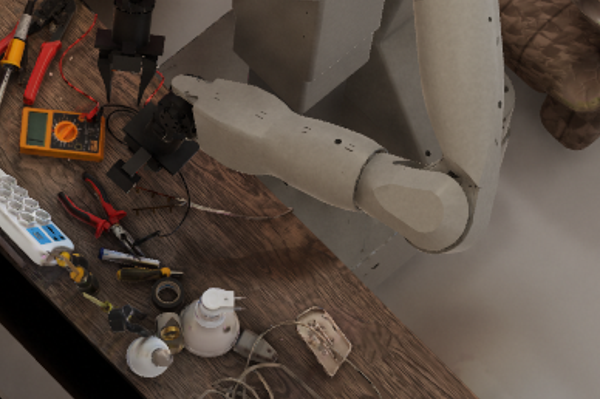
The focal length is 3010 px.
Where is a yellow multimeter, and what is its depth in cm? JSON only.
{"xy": [57, 130], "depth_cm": 454.7}
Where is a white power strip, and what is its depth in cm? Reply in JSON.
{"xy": [27, 234], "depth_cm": 440.9}
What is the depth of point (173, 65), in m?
5.17
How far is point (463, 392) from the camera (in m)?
4.40
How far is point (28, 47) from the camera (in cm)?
462.9
